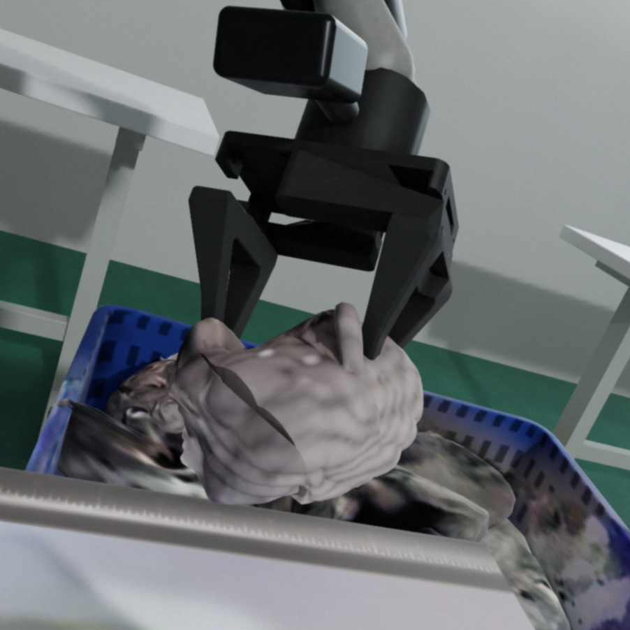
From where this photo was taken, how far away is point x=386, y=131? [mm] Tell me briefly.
The camera is 319 millimeters from point x=386, y=131.

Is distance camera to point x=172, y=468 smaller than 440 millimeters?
No

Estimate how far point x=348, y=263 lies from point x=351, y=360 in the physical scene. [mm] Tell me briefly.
They're about 88 millimeters apart.

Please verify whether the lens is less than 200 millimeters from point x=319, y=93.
No

